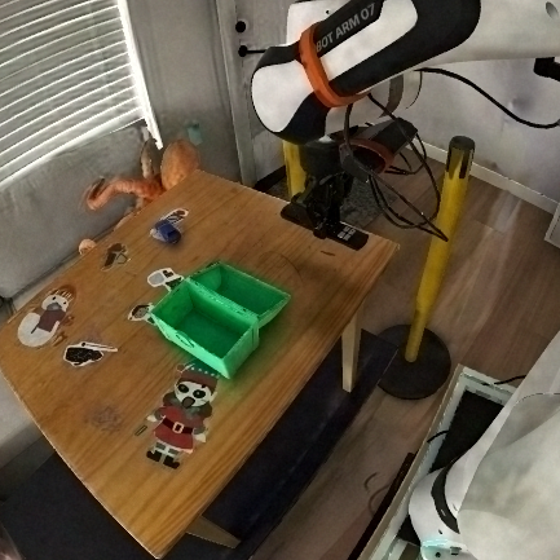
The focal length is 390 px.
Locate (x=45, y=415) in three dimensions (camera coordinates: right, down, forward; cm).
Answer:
(-34.3, 20.5, 48.8)

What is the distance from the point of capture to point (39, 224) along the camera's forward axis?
1320 mm

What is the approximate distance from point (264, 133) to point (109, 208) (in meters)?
1.150

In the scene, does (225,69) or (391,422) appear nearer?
(391,422)

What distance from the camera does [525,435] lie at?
227mm

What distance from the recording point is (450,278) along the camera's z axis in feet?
6.019

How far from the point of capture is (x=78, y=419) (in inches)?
19.10

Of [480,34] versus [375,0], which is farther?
[375,0]

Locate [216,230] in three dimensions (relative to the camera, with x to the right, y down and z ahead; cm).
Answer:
(-11.9, -9.2, 73.0)

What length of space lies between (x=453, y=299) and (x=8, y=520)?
1945mm

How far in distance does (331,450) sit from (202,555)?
0.414m

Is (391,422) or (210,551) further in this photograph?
(391,422)

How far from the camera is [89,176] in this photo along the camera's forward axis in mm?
1410

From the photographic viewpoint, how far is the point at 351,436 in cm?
137.9

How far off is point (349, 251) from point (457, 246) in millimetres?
1560

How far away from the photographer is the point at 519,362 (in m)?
1.483

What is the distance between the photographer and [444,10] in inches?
6.52
